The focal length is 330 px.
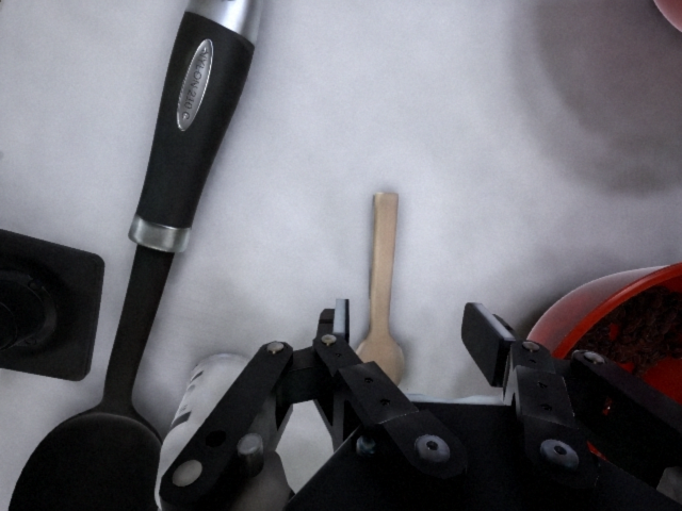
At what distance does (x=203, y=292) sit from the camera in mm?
187

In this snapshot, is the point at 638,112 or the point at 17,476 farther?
the point at 17,476

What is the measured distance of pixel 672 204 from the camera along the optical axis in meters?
0.198

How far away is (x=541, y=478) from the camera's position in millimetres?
63

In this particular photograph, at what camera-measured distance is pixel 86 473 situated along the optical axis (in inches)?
7.95

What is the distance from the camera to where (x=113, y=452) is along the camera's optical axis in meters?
0.207

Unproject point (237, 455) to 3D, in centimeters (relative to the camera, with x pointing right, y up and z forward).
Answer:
(-2.4, -4.6, 7.6)

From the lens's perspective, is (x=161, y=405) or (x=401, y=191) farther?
(x=161, y=405)

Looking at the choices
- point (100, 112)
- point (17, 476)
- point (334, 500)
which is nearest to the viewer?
point (334, 500)

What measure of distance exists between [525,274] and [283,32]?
18.7 centimetres

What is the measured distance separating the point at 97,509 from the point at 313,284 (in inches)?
7.57

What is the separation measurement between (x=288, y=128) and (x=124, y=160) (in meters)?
0.083

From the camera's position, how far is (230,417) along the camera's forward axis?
0.273 ft

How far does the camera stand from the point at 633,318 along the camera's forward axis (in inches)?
8.09

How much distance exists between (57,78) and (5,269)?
0.097 meters

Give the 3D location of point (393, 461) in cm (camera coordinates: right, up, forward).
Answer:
(1.1, -4.3, 6.9)

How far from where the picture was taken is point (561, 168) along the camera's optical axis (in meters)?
0.185
